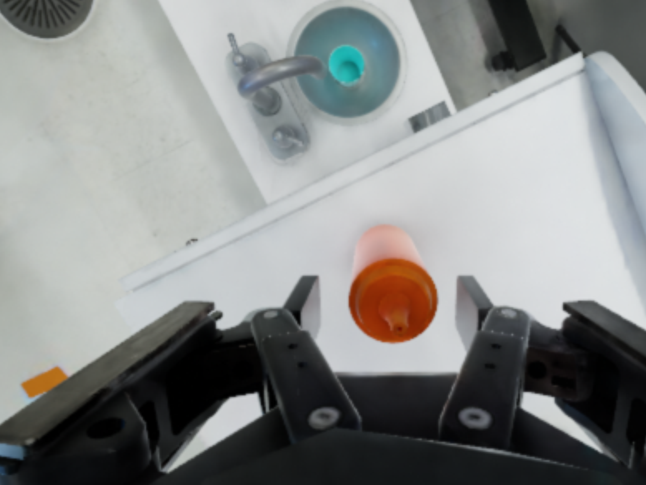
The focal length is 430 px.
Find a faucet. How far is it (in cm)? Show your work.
Location: (251, 82)
Edge pixels: (244, 98), (317, 58)
Span in the image = √((317 - 244)² + (98 - 58)²) = 83 px
True span ≈ 9.1 cm
Depth = focal length × true span / span in the image = 430 × 9.1 / 83 = 47.1 cm
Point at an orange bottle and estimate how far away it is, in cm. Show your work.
Location: (392, 258)
Edge pixels: (348, 305), (424, 267)
Span in the image = √((424 - 348)² + (305 - 267)²) = 85 px
True span ≈ 3.3 cm
Depth = focal length × true span / span in the image = 430 × 3.3 / 85 = 16.7 cm
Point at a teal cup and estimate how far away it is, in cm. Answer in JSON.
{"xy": [352, 58], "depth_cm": 62.7}
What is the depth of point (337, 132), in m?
0.606
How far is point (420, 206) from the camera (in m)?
0.247
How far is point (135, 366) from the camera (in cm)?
9.1
